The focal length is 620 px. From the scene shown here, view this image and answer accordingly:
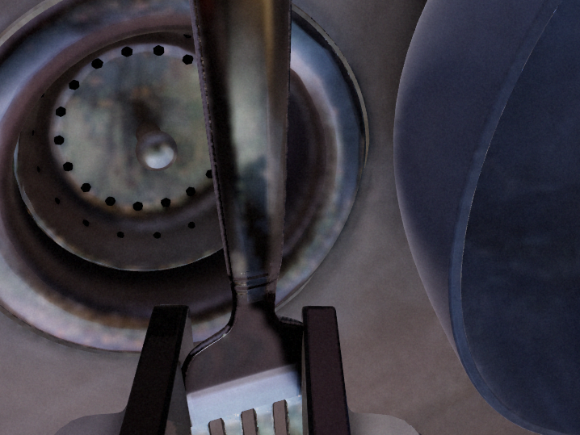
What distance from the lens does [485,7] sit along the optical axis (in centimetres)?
11.0

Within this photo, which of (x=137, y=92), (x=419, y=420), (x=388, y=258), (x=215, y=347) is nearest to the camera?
(x=215, y=347)

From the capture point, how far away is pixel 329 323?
0.385ft

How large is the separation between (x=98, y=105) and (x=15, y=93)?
43mm

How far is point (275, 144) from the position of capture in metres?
0.088

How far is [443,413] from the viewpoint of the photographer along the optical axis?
24.7cm

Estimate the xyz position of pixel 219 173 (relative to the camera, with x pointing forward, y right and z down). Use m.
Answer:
(0.087, -0.010, -0.006)

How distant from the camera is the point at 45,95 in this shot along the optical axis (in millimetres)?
173

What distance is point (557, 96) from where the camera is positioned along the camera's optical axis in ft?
0.610

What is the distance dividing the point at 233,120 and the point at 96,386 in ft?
0.452

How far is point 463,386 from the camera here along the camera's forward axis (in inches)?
9.76

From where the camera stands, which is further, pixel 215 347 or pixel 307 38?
pixel 307 38

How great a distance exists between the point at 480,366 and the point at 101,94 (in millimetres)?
129

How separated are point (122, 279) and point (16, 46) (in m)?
0.084

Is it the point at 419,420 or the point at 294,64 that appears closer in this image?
the point at 294,64

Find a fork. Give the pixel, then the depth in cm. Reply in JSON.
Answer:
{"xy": [229, 86], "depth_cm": 8.1}

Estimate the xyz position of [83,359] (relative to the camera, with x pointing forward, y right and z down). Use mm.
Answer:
(187, -62, 43)

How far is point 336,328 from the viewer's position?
4.57 inches
